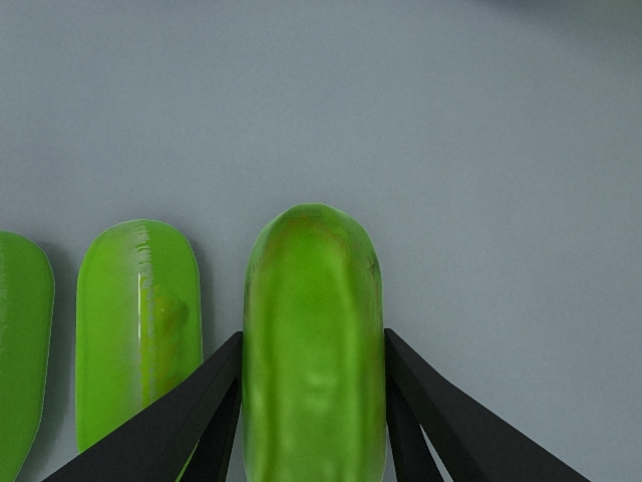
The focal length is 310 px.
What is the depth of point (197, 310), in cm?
13.0
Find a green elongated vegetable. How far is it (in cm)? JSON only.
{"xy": [293, 410], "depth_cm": 8.2}
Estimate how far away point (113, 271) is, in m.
0.114
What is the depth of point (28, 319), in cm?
12.9
